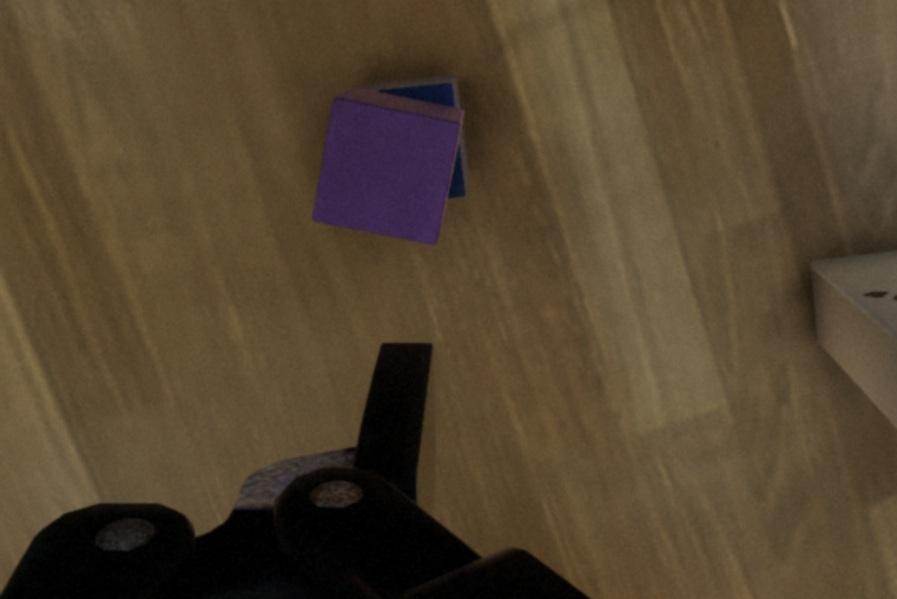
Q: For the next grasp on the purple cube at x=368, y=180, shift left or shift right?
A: That's left.
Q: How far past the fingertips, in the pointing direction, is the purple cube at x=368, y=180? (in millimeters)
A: About 69 millimeters along the axis.
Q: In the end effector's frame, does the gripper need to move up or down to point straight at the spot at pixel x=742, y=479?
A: In the gripper's own frame, the vertical direction toward the spot at pixel x=742, y=479 is down.
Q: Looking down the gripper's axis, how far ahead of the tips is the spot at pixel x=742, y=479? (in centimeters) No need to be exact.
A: Around 11 centimeters to go.
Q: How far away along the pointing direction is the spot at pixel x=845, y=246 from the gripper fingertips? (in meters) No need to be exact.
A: 0.12 meters from the fingertips.
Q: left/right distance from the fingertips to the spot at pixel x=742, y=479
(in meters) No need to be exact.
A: 0.03 meters right, roughly.
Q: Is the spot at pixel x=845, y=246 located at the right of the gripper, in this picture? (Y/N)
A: Y
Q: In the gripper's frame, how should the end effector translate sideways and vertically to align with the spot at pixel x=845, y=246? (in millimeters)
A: It's 54 millimeters right and 20 millimeters down in the gripper's frame.
